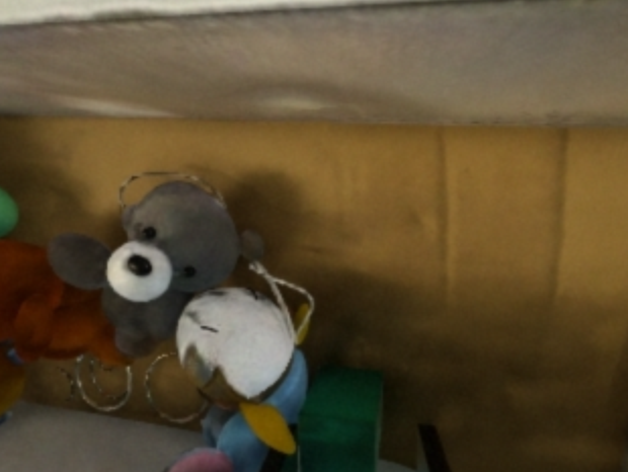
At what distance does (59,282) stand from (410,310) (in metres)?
0.137

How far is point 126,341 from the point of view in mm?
138

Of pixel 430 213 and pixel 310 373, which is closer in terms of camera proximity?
pixel 430 213

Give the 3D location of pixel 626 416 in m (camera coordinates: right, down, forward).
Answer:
(0.118, 0.067, 0.099)

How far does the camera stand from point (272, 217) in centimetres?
13.5

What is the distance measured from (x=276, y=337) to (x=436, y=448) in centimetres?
6.7

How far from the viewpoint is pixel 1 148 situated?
17.2 centimetres

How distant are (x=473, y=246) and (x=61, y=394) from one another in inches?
8.93

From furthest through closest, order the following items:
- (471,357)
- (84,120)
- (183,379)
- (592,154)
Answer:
(183,379)
(84,120)
(471,357)
(592,154)

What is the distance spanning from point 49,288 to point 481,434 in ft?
0.589

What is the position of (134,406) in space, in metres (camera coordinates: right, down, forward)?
(-0.087, 0.087, 0.189)

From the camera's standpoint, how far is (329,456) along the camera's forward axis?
12.3 centimetres

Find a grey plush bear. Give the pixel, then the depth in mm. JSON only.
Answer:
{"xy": [142, 312], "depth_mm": 123}

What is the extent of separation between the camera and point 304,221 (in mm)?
130

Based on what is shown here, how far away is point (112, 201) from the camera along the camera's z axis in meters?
0.162

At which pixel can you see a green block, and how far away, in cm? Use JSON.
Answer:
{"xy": [353, 416], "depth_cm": 11.8}

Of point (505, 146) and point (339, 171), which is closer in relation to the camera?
point (505, 146)

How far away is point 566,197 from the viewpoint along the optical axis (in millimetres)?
91

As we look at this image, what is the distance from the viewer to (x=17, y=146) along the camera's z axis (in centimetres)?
16.9
